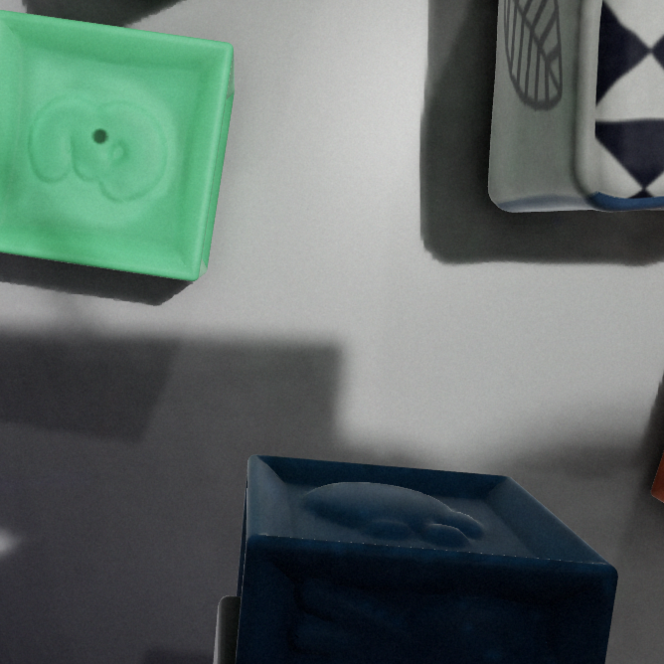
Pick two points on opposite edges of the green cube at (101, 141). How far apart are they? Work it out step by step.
Real size ≈ 5.4 cm
Edge pixels: (84, 265), (118, 26)
Apparent size = √((118 - 84)² + (265 - 26)²) = 241 px
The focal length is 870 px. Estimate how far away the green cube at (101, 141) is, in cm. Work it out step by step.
Distance = focal length · real size / apparent size = 870 · 5.4 / 241 = 19.5 cm
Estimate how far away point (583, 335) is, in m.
0.253
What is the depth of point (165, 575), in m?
0.269
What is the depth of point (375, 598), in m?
0.130
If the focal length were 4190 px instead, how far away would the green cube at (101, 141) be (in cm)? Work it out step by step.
Distance = focal length · real size / apparent size = 4190 · 5.4 / 241 = 93.9 cm
